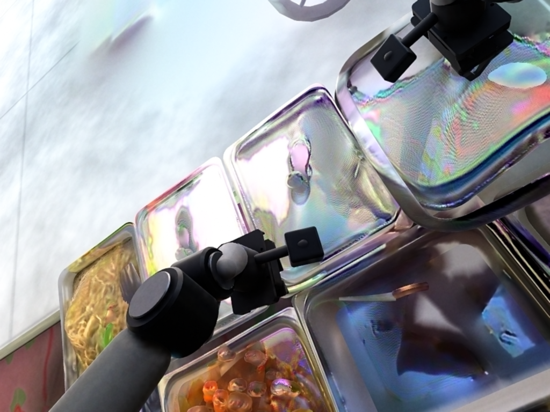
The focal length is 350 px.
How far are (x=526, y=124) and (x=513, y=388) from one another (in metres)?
0.342

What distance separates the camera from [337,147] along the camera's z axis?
24.11 inches

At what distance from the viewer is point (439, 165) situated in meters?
0.483

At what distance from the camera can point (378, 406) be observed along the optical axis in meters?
0.517

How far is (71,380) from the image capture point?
771mm

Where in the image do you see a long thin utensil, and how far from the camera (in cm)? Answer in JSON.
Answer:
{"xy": [410, 288], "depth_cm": 53.8}

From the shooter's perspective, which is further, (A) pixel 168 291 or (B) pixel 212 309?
(B) pixel 212 309

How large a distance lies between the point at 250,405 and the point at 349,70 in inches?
22.93

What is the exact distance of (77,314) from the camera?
29.86 inches

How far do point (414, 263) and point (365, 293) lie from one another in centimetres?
9.4

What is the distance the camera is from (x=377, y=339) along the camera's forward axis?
21.61 inches

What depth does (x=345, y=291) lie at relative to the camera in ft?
1.890

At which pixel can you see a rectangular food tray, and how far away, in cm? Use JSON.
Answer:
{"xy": [216, 163], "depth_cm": 75.8}

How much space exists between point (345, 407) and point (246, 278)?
24.3 cm

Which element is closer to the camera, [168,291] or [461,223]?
[168,291]

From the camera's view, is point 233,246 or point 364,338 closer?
point 233,246

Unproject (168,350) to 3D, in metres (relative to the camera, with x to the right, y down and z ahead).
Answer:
(-0.092, 0.124, 0.299)

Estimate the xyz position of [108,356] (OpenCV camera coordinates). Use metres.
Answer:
(-0.134, 0.121, 0.279)

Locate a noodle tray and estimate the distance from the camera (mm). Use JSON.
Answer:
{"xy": [127, 230], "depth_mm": 829}

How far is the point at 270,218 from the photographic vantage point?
64.5cm
